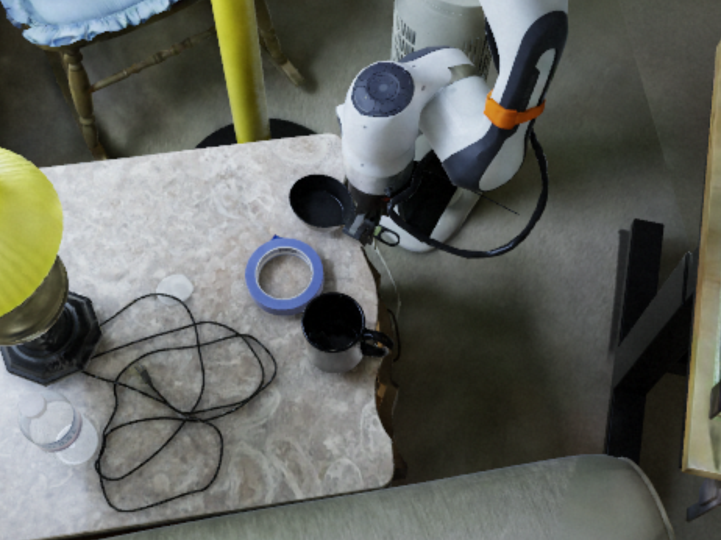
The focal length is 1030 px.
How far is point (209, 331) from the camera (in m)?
1.422
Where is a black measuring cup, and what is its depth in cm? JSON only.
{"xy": [330, 205], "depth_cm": 150.7}
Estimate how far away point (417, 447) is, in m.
1.912
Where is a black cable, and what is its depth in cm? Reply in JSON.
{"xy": [145, 378], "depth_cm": 138.0}
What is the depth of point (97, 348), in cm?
140.8
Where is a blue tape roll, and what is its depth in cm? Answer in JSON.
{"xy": [256, 266], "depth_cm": 143.7}
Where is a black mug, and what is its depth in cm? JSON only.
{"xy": [339, 312], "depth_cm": 140.4}
